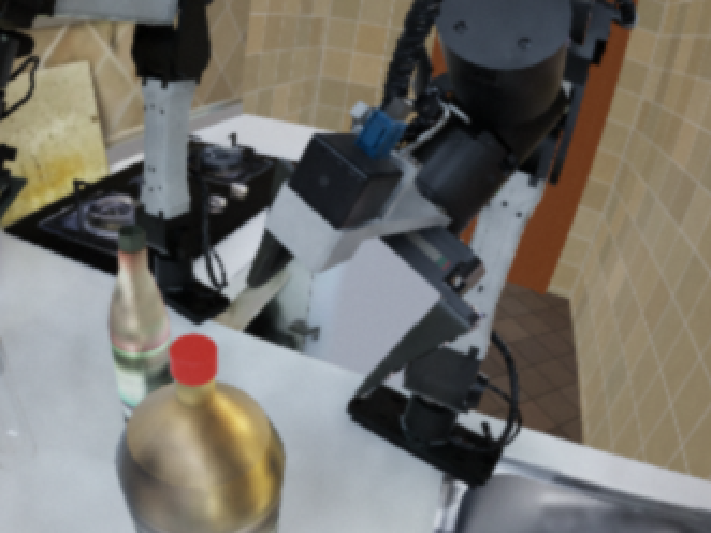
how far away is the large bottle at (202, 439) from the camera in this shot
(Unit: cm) 31.4 centimetres
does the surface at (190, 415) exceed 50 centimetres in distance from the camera no
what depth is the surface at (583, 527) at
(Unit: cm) 56.7 centimetres
